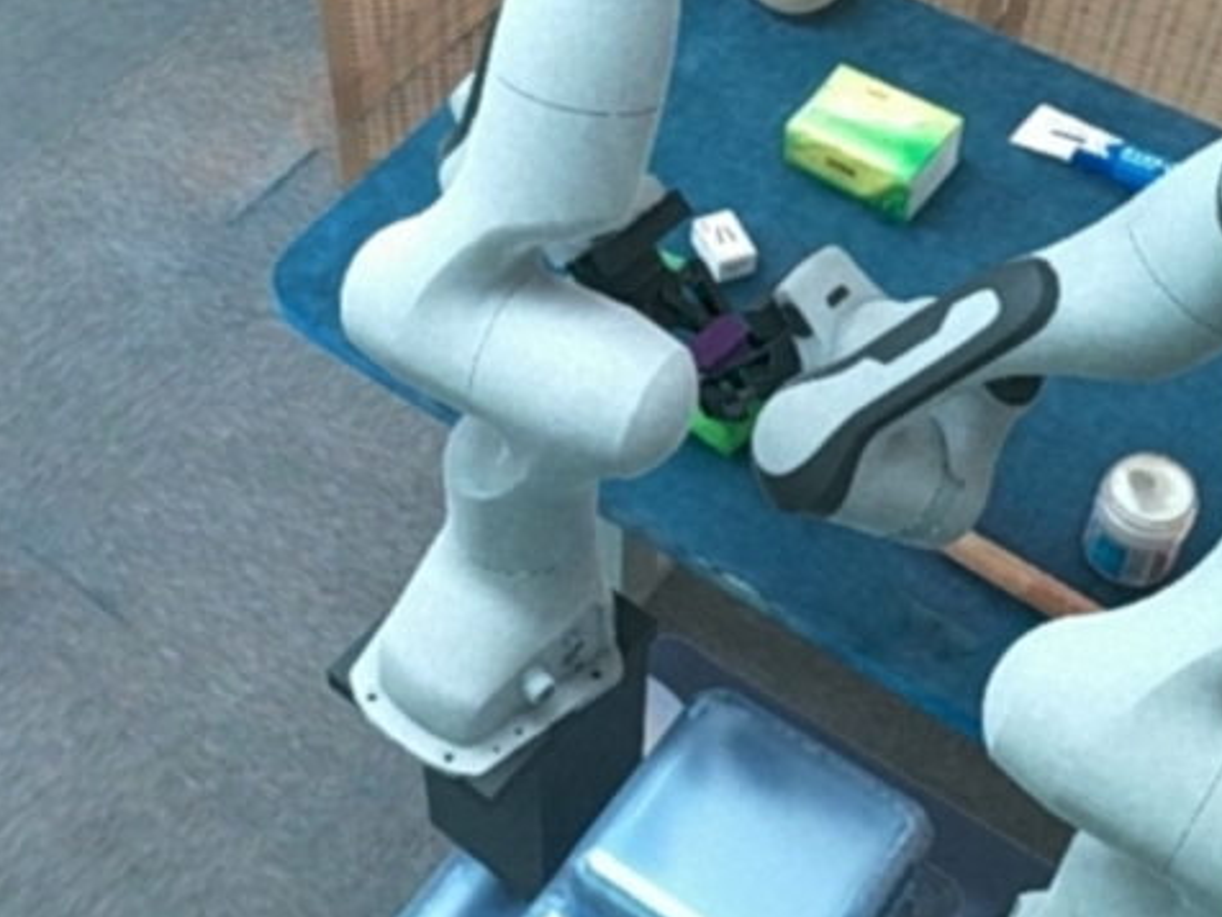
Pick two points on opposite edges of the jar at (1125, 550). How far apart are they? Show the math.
True span ~ 6.7 cm
Opposite edges: (1086, 536), (1170, 568)
Span in pixels = sqrt((1170 - 1086)**2 + (568 - 536)**2) = 90 px
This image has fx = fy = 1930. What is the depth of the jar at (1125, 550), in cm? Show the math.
Depth = focal length * true span / span in pixels = 1930 * 6.7 / 90 = 143.7 cm
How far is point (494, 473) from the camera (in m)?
1.317
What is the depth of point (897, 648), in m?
1.516
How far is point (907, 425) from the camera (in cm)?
128.6
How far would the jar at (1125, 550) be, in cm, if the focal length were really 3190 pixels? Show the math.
Depth = focal length * true span / span in pixels = 3190 * 6.7 / 90 = 237.5 cm
